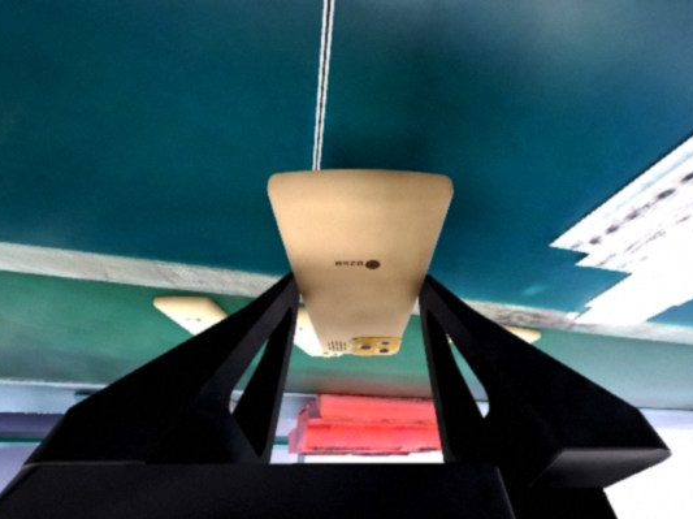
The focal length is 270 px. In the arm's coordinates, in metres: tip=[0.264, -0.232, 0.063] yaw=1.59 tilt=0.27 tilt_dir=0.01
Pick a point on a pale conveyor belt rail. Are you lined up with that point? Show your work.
Pale conveyor belt rail: at (113, 267)
Going straight down, the gripper lands at: (361, 195)
Gap right in the image ≈ -0.195 m
Gap up in the image ≈ -0.078 m
Image right, in the arm's axes = (cos(yaw), sin(yaw)) = (cos(1.59), sin(1.59)) = (-0.019, 1.000)
Image up, in the arm's axes = (-sin(yaw), cos(yaw)) = (-1.000, -0.019)
Move = gap right * image right + gap up * image up = -0.195 * (-0.019, 1.000) + (-0.078) * (-1.000, -0.019) = (0.082, -0.194) m
New position = tip + move = (0.264, -0.232) + (0.082, -0.194) = (0.346, -0.426) m
Length of the move = sqrt(0.082^2 + (-0.194)^2) = 0.211 m
Lined up (within 0.02 m)? 0.211 >= 0.02, so no
